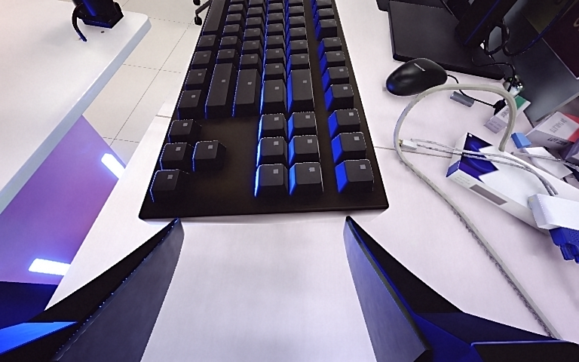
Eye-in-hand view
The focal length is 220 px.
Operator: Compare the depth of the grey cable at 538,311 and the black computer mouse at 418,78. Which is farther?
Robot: the black computer mouse
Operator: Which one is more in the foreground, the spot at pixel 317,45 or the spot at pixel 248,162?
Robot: the spot at pixel 248,162
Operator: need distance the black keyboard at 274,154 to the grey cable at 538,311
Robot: about 30.8 cm
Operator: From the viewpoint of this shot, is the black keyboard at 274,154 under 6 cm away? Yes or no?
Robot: no
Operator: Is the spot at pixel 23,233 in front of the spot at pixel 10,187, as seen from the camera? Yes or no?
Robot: no
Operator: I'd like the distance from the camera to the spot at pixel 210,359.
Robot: about 18.0 cm
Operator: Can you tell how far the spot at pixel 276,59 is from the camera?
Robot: about 16.2 cm
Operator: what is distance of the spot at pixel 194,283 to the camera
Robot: about 20.5 cm
